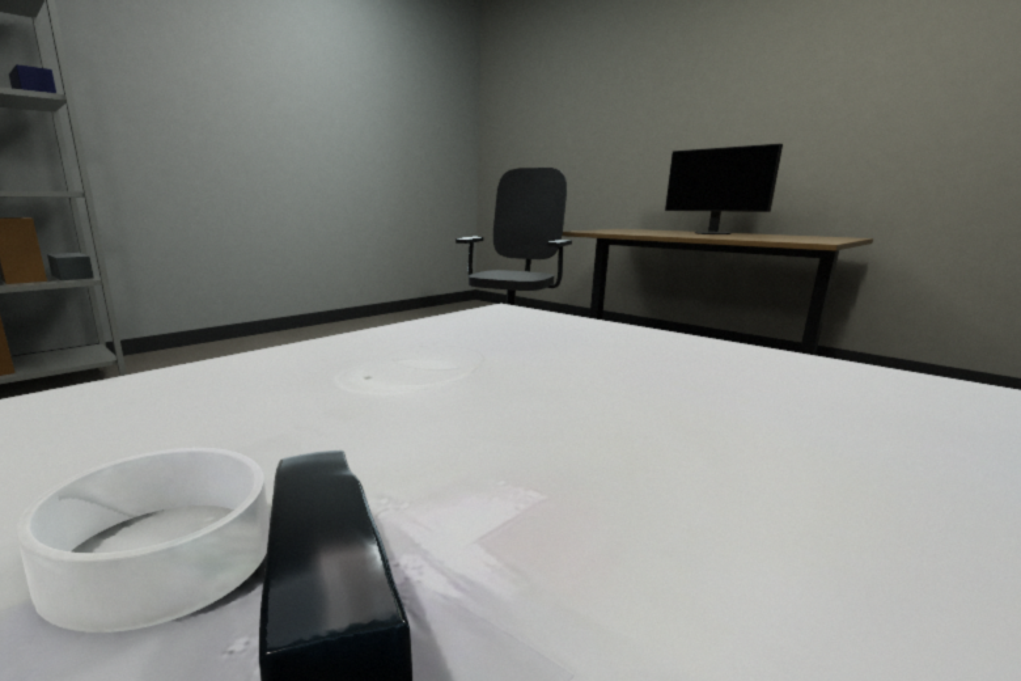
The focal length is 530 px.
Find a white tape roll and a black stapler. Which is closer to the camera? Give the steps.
White tape roll: at (144, 579), depth ≈ 20.1 cm
Black stapler: at (312, 607), depth ≈ 13.2 cm
Comparison: 13.2 < 20.1
Closer: black stapler
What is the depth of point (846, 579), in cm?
23.4
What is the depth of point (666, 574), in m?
0.237
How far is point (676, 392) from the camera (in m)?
0.467
